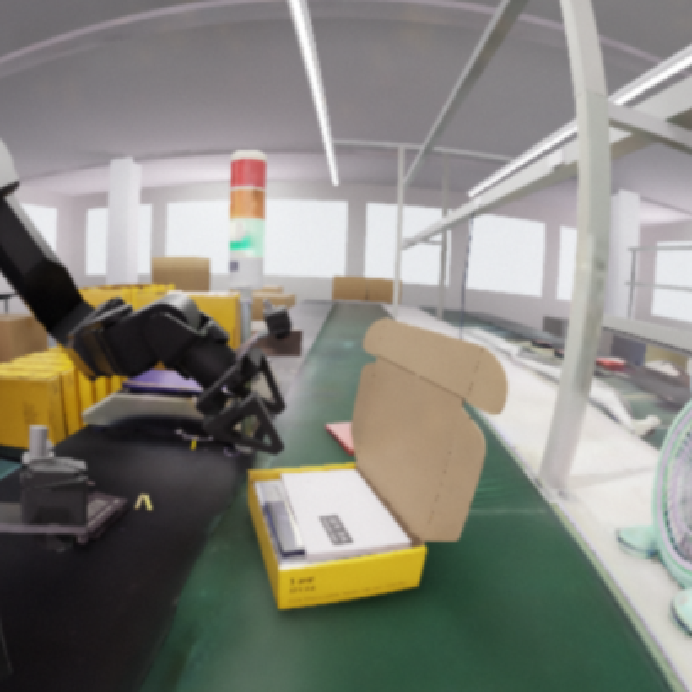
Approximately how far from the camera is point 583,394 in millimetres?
576

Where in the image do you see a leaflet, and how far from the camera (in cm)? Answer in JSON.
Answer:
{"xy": [350, 515], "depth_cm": 44.2}

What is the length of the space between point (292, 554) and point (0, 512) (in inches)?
11.86

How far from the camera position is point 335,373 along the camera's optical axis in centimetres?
129.9

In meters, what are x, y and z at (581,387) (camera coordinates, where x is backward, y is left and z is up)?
(-0.575, -0.345, -0.054)

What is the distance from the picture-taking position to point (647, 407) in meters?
1.149

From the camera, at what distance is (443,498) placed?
1.222 feet

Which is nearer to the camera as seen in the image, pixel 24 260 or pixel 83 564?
pixel 83 564

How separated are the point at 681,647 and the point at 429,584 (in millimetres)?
281

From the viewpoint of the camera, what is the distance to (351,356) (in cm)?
158.4

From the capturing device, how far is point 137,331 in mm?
429

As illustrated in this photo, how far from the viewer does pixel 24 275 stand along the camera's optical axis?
51.8cm

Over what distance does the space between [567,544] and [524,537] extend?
0.199 ft

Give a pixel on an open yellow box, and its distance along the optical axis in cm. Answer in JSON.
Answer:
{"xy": [397, 451], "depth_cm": 46.5}

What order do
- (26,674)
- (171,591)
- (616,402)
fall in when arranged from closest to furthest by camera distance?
1. (26,674)
2. (171,591)
3. (616,402)

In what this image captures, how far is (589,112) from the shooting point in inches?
20.07

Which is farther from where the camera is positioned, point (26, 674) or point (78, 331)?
point (78, 331)

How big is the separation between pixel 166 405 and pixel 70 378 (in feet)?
0.896

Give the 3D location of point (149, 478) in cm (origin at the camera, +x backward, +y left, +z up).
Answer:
(-55.5, 27.7, -18.8)
